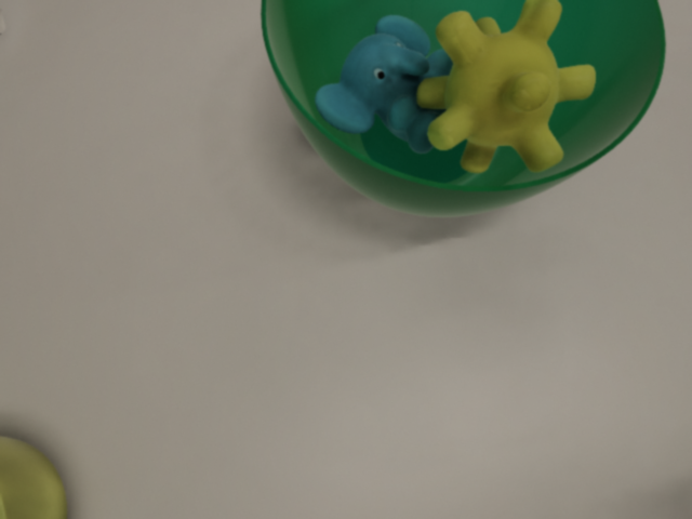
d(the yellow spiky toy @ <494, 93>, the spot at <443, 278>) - 89 mm
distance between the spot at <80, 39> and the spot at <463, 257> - 248 mm
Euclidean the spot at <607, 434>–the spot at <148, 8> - 333 mm
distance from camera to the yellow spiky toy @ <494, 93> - 178 mm
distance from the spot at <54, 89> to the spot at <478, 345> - 264 mm
